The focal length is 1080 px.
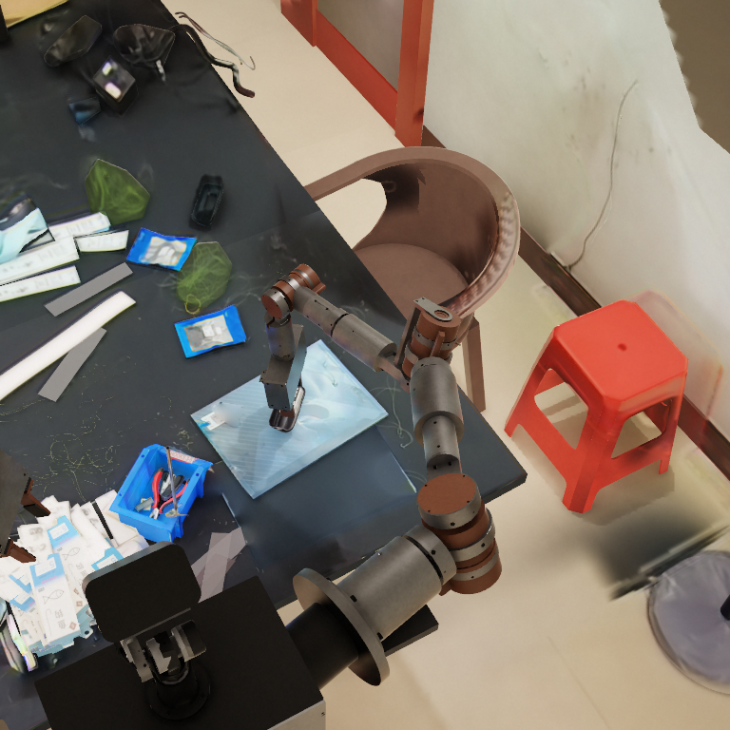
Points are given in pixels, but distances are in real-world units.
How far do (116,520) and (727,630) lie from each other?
1584 millimetres

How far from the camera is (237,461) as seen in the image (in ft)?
6.908

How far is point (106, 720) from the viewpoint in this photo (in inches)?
47.76

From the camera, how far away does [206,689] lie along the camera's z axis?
4.037 feet

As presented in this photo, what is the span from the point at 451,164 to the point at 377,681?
5.195 ft

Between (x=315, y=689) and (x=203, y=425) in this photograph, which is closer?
(x=315, y=689)

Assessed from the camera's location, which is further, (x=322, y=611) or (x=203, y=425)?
(x=203, y=425)

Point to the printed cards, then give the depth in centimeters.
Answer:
(45, 574), 186.2 centimeters

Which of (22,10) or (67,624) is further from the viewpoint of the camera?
(22,10)

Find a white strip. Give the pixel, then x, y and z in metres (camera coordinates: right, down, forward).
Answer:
[73, 337], at (-0.617, -0.057, 2.278)

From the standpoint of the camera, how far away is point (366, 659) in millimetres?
1348

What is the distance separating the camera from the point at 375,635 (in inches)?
52.86

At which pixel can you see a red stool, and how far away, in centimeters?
(643, 373), 264.6 centimeters

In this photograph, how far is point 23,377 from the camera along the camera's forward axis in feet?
7.256

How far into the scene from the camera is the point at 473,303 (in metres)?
2.472

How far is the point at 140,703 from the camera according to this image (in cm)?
122.5

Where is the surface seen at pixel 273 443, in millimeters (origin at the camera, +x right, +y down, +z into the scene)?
(-182, 155, 2133)

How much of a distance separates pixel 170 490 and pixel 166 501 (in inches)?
0.85

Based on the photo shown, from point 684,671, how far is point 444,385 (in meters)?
1.417

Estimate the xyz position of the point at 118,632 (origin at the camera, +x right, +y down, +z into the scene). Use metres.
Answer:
(-0.251, 0.272, 1.096)
